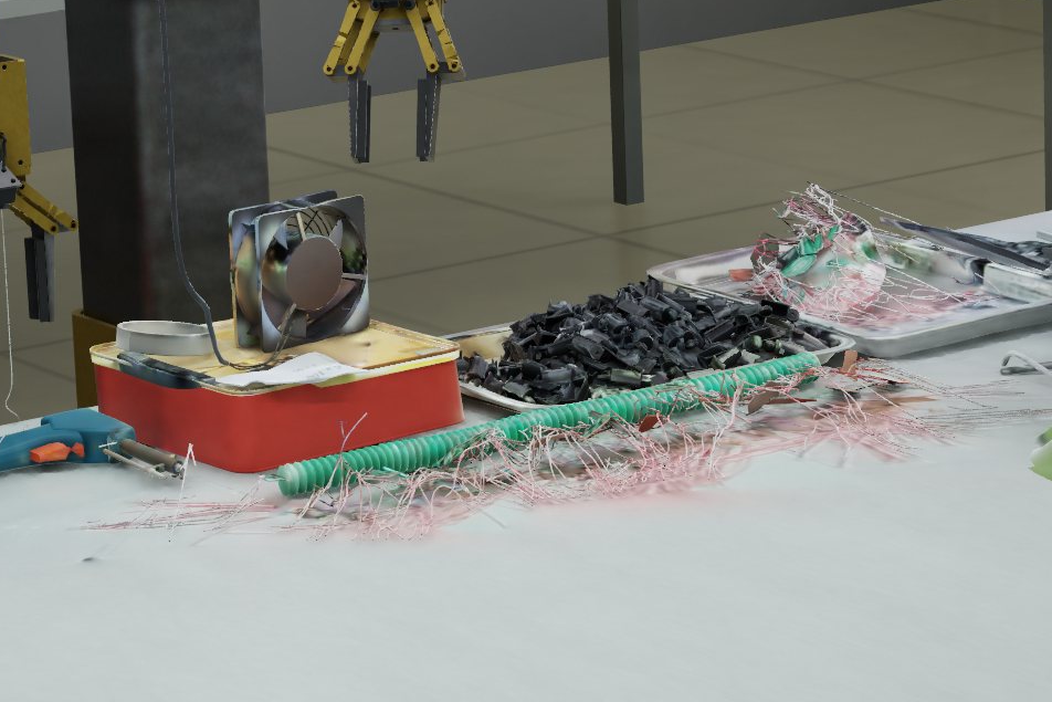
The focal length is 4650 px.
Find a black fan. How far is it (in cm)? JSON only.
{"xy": [342, 274], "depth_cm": 396.8}
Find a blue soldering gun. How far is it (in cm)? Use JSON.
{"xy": [73, 429], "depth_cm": 383.3}
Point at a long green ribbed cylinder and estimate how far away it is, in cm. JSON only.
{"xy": [340, 472], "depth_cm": 372.2}
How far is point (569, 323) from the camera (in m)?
4.040
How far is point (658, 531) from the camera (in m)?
3.573
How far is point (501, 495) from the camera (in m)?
3.690
